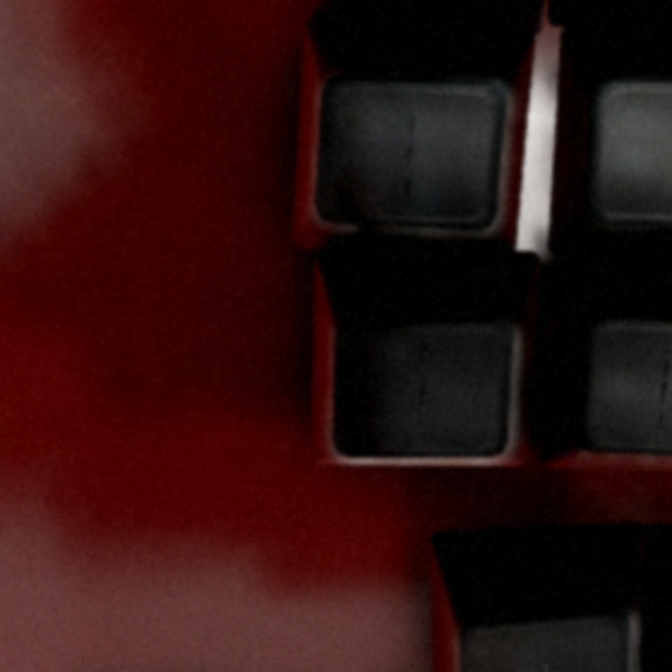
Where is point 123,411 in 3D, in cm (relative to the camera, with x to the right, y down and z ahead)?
(-1.8, 0.6, 13.9)

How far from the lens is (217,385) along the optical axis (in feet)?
0.455

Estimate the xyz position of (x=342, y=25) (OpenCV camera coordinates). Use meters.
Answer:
(0.000, -0.024, 0.132)

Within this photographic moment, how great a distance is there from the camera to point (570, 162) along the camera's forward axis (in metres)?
0.132

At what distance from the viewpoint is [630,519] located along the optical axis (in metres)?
0.143

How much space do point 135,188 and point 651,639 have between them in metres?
0.058

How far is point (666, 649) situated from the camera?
139mm

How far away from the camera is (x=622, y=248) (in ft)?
0.445

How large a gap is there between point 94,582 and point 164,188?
35 millimetres

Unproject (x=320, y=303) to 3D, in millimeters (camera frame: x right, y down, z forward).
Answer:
(-1, -3, 135)

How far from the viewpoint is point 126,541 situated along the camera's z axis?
0.141 m

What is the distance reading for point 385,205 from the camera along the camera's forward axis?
0.125 metres

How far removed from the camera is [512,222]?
0.134 meters

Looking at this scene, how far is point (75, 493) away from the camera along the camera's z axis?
14.0cm
